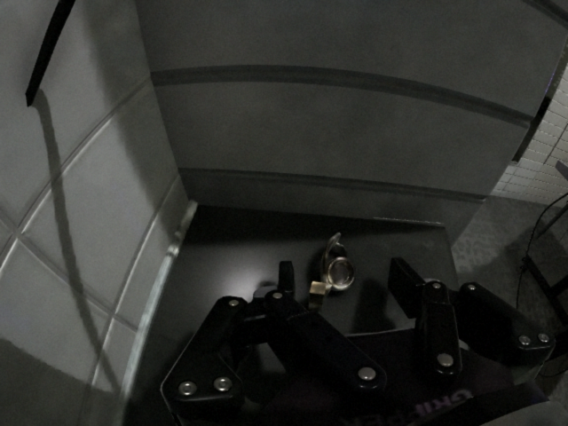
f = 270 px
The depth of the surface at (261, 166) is 18 cm.
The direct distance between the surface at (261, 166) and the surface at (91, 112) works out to 11 cm.
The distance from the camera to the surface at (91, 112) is 9 cm.
